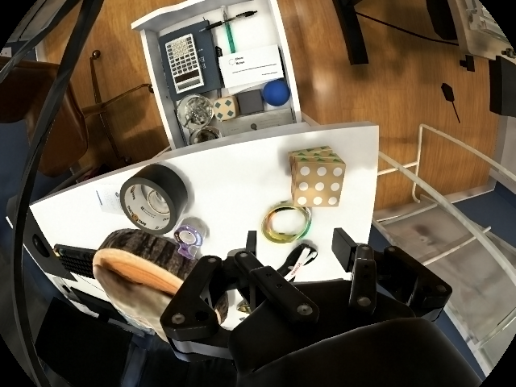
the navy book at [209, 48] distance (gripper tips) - 440 millimeters.
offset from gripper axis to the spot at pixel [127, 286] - Left: 286 millimeters and down: 173 millimeters.
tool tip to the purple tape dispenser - 213 millimeters.
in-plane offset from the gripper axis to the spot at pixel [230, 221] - Left: 75 millimeters and down: 43 millimeters.
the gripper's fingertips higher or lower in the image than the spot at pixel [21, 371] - Higher.
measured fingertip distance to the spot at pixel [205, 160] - 169 millimeters.
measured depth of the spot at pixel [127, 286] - 309 millimeters.
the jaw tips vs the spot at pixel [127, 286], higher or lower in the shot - Higher.
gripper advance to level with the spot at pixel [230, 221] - 148 millimeters.
